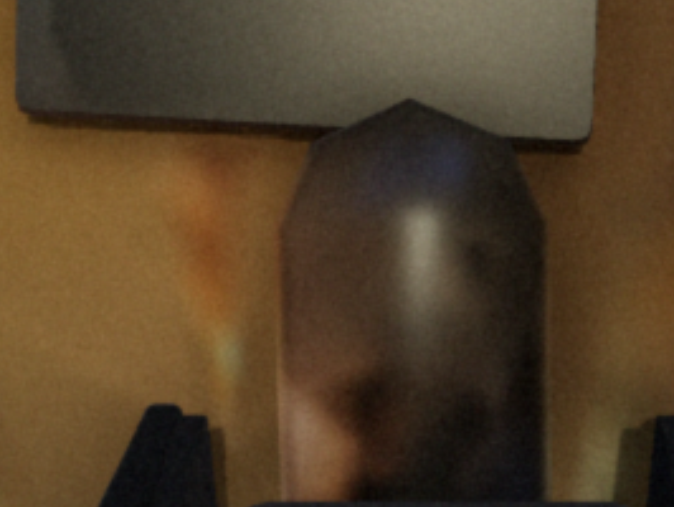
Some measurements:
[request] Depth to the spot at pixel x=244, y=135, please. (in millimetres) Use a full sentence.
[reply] The camera sees the spot at pixel x=244, y=135 at a depth of 164 millimetres.
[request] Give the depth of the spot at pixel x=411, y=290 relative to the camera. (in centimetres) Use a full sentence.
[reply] In this image, the depth of the spot at pixel x=411, y=290 is roughly 14.2 centimetres.
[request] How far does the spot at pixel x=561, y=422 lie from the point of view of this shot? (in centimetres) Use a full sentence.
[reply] The camera is separated from the spot at pixel x=561, y=422 by 16.4 centimetres.
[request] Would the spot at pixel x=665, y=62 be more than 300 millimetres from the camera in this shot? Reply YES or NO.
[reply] NO
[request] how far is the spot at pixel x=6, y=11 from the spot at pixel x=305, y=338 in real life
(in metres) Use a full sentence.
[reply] The spot at pixel x=305, y=338 and the spot at pixel x=6, y=11 are 0.058 metres apart.
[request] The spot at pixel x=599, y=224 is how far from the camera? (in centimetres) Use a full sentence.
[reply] The distance between the lens and the spot at pixel x=599, y=224 is 16.2 centimetres.
